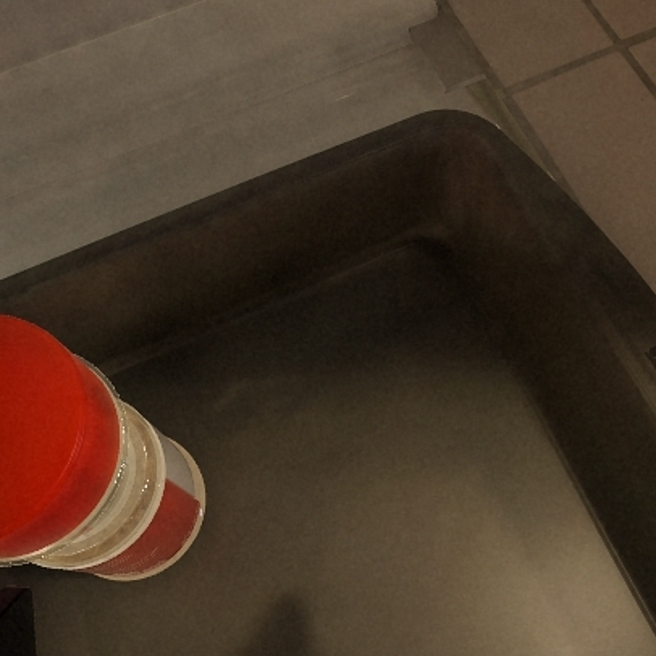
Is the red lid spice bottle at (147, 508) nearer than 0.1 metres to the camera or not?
No.

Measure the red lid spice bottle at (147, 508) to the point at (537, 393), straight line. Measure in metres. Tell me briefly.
Just about 0.133 metres.

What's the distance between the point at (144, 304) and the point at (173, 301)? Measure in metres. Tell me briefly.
My estimate is 0.009 metres.

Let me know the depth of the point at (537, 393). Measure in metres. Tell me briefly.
It's 0.250 metres away.

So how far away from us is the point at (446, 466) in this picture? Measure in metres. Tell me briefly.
Estimated at 0.245 metres.

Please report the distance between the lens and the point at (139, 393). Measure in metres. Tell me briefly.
Around 0.258 metres.

